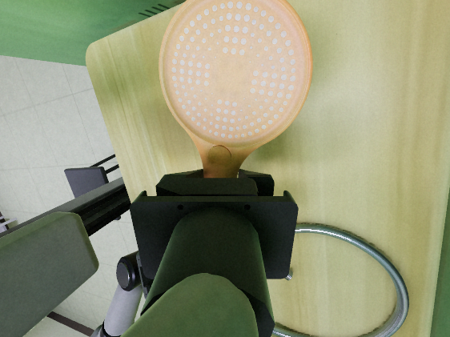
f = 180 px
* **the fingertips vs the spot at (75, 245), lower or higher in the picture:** higher
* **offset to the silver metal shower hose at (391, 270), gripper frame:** 10.5 inches right; 7.0 inches down; 0.7 inches forward
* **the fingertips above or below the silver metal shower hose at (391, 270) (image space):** above
